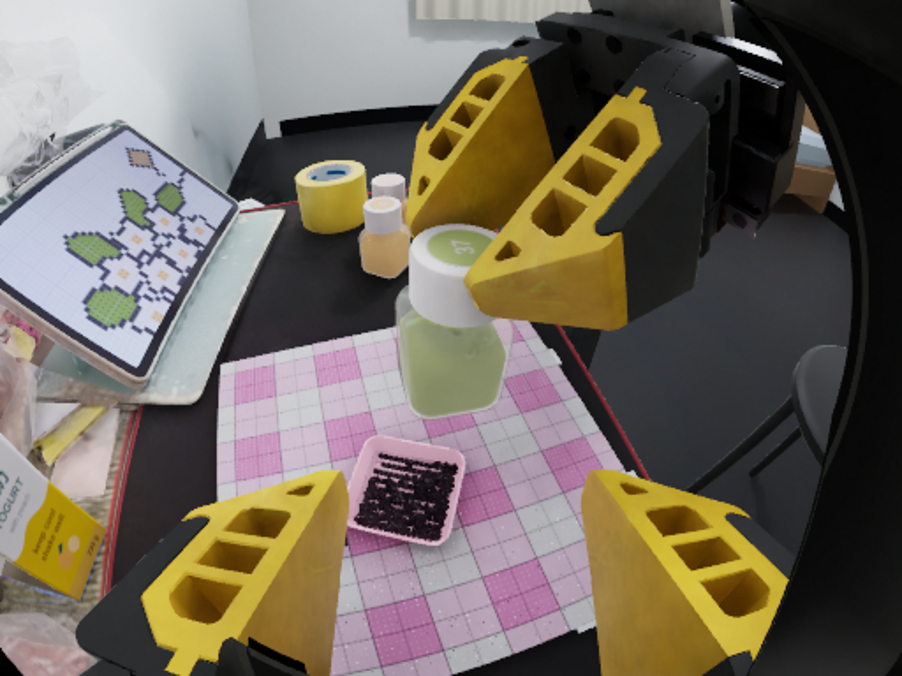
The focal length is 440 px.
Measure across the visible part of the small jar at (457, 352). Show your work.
Actual size: about 3.7 cm
Edge pixels: (396, 352), (510, 352)
Apparent size = 510 - 396 = 114 px
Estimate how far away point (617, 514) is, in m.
0.081
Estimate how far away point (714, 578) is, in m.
0.054
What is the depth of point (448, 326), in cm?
12.0
